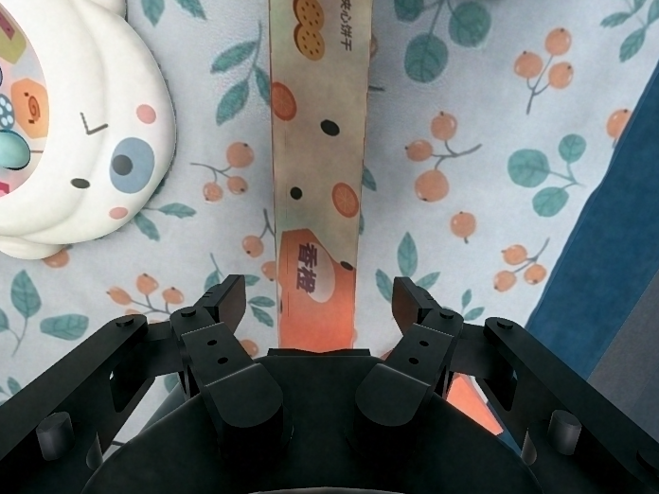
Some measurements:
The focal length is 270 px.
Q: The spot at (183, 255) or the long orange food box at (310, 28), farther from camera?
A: the spot at (183, 255)
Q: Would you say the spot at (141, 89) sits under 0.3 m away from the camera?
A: yes
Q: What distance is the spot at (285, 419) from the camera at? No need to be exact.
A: 0.06 m
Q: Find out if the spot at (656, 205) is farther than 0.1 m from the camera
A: yes
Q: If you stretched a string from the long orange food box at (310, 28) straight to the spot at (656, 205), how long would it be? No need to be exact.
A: 0.34 m
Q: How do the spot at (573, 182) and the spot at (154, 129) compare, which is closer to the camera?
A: the spot at (154, 129)
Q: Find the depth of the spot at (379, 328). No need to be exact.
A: 0.27 m
